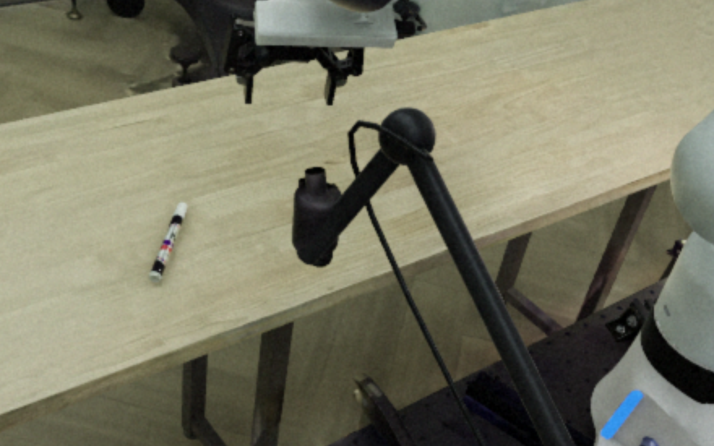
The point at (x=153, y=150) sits 1.3 metres from the camera.
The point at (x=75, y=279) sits 1.1 metres from the camera.
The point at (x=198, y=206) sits 1.2 metres from the camera.
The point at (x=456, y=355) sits 2.0 metres from the camera.
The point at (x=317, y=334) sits 2.0 metres from the camera.
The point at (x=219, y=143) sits 1.3 metres from the camera.
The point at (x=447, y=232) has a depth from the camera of 0.6 metres.
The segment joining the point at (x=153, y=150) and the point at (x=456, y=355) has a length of 1.0 metres.
